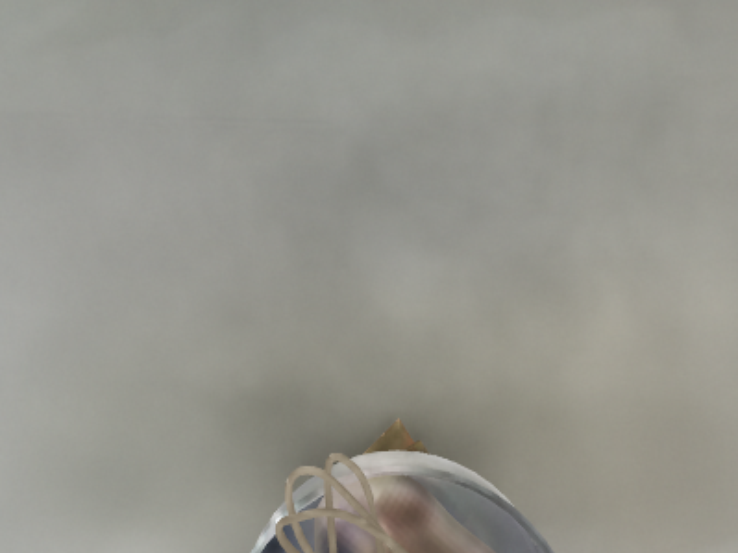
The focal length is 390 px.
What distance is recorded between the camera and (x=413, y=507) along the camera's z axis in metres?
0.09

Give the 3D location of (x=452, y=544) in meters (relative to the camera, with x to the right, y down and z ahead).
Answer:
(0.019, 0.059, 0.086)

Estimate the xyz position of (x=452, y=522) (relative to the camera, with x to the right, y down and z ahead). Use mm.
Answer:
(19, 55, 89)

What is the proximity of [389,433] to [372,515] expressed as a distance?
4.9 centimetres

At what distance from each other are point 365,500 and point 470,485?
0.077 ft

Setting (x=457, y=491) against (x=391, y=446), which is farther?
(x=391, y=446)

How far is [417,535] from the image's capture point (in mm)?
86

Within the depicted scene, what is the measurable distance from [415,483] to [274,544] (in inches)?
1.57

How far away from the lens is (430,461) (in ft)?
0.31

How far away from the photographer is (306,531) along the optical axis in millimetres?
98

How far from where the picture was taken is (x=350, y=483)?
9.0 cm

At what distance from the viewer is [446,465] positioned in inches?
3.71

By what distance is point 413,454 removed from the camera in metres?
0.10

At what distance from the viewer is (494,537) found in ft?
0.32

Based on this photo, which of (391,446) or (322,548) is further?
(391,446)

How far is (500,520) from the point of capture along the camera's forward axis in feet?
0.32

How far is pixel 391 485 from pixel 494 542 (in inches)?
1.34

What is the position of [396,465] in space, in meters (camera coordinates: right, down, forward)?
(0.007, 0.043, 0.090)
